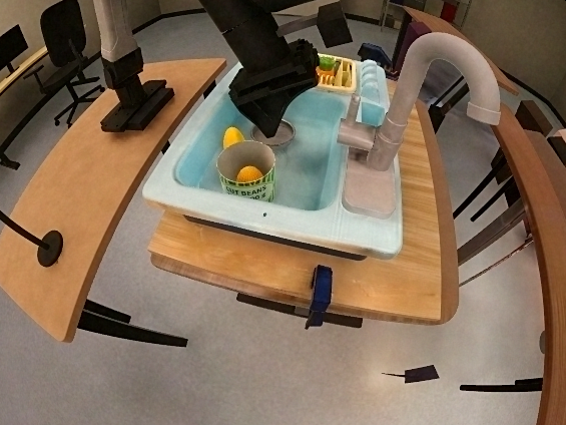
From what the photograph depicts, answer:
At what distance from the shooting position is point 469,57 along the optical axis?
0.094 metres

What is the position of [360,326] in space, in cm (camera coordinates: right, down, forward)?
(28.6, 41.7, 81.6)

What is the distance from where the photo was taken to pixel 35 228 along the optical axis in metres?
0.326

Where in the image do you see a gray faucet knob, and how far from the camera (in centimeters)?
(351, 130), 21.1 centimeters

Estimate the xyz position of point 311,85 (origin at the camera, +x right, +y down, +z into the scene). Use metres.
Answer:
(0.029, -0.130, 0.232)

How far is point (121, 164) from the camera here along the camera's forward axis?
0.406 m

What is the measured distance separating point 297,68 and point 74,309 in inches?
17.27

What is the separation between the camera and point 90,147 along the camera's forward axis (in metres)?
0.440

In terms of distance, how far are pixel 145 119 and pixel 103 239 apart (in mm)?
274

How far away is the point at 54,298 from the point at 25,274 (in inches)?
4.70

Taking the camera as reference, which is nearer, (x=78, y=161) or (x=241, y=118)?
(x=241, y=118)

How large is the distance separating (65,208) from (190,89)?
40.3 centimetres

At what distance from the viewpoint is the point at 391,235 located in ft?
0.689

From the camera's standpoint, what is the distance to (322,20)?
0.171 m

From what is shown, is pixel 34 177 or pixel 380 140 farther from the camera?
pixel 34 177

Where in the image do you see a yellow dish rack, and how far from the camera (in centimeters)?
(340, 83), 33.7 centimeters

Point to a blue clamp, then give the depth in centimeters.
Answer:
(322, 272), 24.3 centimeters

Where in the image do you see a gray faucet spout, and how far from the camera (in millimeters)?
(393, 121), 188 millimeters

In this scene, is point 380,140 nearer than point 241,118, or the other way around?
point 380,140

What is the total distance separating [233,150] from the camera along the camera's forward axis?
275mm

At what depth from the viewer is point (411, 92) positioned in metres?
0.159
